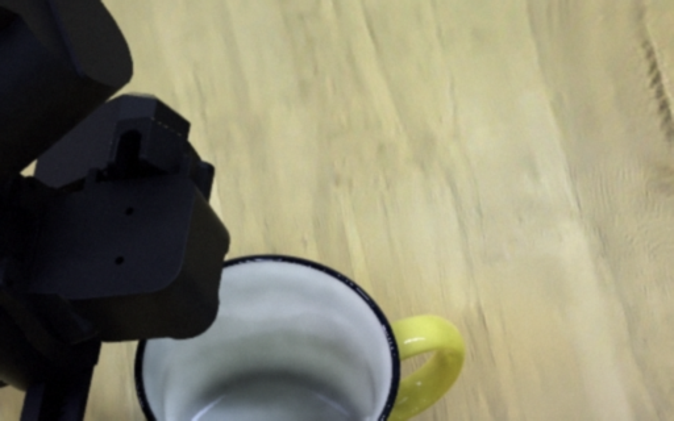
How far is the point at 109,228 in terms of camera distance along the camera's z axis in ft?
2.781

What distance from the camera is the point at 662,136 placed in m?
1.087

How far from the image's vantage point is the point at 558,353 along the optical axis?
40.48 inches

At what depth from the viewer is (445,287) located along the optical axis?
1.046 meters

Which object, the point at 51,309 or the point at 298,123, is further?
the point at 298,123

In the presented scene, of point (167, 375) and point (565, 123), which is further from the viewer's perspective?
point (565, 123)

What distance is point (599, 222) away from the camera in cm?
106.3

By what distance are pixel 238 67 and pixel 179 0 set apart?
47 millimetres

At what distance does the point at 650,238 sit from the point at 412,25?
151 mm

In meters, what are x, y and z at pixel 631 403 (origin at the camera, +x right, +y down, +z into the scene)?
(0.120, 0.079, 1.015)

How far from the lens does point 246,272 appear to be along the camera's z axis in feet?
3.044

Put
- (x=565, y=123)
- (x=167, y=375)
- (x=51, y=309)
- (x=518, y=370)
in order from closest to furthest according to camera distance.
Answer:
(x=51, y=309) → (x=167, y=375) → (x=518, y=370) → (x=565, y=123)

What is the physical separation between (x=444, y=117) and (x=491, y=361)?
123 millimetres

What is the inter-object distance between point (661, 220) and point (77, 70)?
355 millimetres

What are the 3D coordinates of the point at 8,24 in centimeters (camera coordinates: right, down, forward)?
(-10.3, -5.9, 78.3)

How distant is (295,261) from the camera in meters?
0.926

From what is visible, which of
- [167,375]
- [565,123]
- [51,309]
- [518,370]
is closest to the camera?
[51,309]

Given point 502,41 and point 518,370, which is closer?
point 518,370

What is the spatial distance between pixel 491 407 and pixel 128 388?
0.149 metres

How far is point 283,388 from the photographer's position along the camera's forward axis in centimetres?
98.2

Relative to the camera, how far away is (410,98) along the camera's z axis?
1.098 m

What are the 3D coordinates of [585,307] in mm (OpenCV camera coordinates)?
(104, 40, 1040)

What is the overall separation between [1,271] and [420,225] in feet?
0.880
